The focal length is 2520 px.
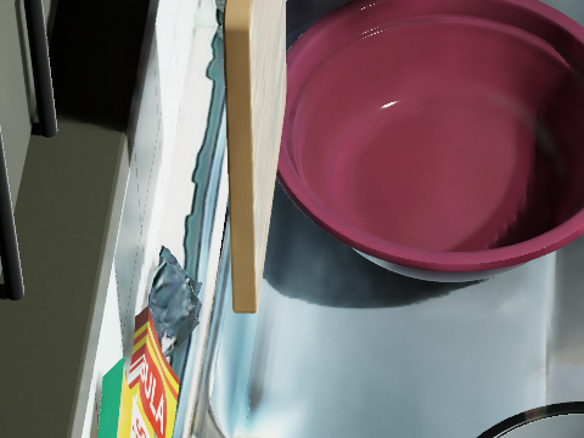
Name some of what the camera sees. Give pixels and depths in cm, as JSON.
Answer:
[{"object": "product packet", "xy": [112, 424], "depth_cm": 179.0}, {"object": "wooden cutting board", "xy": [248, 119], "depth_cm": 169.5}]

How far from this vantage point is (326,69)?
2303 millimetres

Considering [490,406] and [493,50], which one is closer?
[490,406]

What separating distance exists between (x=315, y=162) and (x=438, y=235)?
131 millimetres

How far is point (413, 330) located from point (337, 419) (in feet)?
0.376

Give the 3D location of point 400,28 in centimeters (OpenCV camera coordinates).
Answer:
(10.1, -17.6, 232.9)

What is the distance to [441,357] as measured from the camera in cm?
219.3

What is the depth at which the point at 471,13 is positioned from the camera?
2.329 metres

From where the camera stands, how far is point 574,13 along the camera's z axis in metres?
2.339

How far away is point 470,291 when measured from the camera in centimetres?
223.7

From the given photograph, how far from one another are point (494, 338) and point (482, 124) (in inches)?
9.45

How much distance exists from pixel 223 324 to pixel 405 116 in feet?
1.190

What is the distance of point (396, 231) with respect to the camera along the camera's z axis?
227.1 centimetres

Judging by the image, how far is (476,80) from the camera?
2.356 m

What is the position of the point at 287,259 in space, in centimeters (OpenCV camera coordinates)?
(-0.4, 3.7, 225.8)

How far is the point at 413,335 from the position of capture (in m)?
2.208
